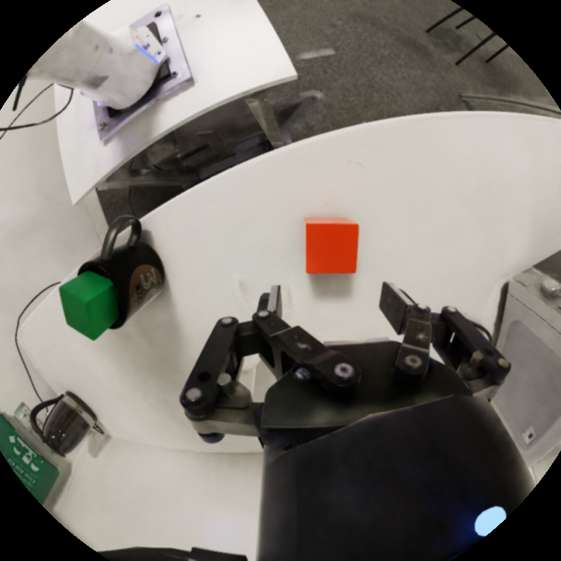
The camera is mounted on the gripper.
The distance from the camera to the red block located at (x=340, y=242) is 7.9 inches.
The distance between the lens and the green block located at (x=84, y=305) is 6.1 inches.
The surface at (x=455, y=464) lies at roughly 0.8 inches from the camera.
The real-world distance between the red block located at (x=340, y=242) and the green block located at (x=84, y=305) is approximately 9.9 inches.
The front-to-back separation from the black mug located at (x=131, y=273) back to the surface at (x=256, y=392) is 5.7 inches.
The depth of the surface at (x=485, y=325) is 11.2 inches.
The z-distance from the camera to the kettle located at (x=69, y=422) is 16.1 inches.
